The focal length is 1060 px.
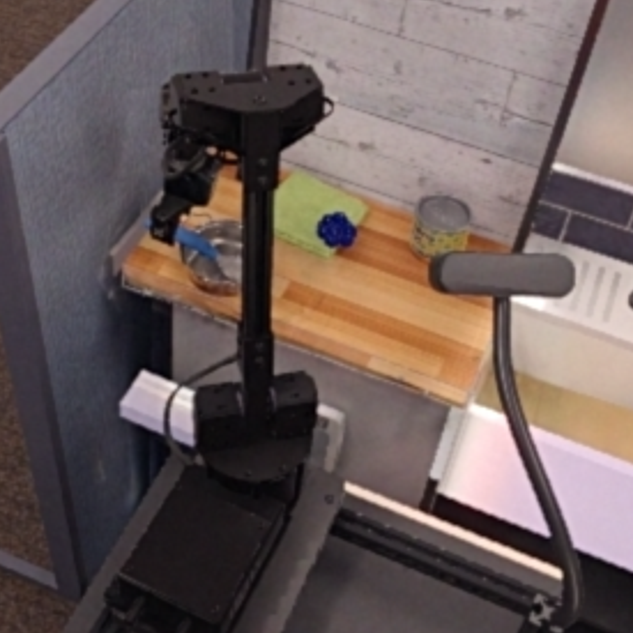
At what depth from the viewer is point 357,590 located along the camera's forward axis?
0.965 m

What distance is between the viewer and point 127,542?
0.969 meters

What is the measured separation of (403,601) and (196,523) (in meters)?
0.222

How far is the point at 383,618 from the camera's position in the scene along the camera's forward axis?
0.950 meters

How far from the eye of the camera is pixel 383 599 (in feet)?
3.156

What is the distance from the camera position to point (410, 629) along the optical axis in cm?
94.6

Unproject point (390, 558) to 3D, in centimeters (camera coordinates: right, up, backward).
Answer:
(6.4, -21.2, -95.8)

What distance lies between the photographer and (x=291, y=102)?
69.2 centimetres

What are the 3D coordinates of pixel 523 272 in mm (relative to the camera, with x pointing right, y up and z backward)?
(128, 28, -664)

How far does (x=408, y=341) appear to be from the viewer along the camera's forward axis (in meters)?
1.111

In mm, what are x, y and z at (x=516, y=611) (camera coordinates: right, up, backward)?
(170, -250, -937)

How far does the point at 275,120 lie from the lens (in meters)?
0.689

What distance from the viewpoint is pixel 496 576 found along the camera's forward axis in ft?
3.083
